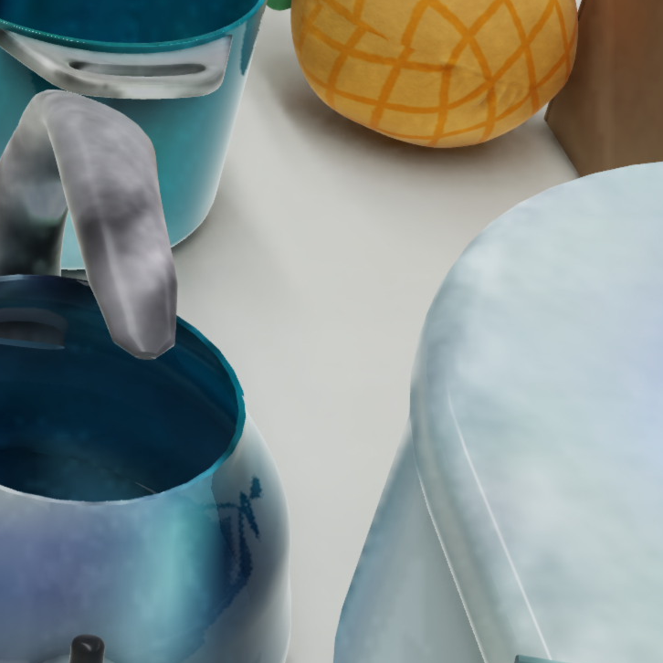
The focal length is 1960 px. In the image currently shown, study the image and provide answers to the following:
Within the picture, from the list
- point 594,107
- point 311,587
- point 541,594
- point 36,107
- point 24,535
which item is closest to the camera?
point 541,594

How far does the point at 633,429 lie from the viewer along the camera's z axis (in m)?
0.221

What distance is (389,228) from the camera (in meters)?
0.622

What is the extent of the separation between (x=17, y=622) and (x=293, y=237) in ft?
0.796

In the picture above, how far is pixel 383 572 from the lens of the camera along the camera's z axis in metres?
0.241

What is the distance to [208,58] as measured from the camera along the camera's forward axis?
0.518 m

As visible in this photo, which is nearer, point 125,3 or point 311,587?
point 311,587

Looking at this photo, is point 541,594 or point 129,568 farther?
point 129,568

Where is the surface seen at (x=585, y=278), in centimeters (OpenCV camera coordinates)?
(3.2, -0.7, 24.4)

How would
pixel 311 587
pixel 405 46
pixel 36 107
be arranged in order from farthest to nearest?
pixel 405 46 → pixel 311 587 → pixel 36 107

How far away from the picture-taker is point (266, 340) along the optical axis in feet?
1.845

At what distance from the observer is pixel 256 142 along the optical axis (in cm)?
64.4

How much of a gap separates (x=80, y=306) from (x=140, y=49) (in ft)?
0.315

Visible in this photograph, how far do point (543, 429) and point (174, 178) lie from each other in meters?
0.349

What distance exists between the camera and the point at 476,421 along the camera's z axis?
21.6 cm

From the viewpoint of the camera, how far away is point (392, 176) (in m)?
0.647

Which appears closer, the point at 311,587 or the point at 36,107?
the point at 36,107

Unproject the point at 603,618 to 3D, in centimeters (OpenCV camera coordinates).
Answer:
(2.7, 2.9, 19.5)

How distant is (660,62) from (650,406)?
412 millimetres

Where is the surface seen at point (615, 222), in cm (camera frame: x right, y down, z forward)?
(3.7, -1.4, 25.6)

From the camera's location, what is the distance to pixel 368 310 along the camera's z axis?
58.5 cm

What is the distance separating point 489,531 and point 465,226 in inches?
17.11

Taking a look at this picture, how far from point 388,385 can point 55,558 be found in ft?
0.624
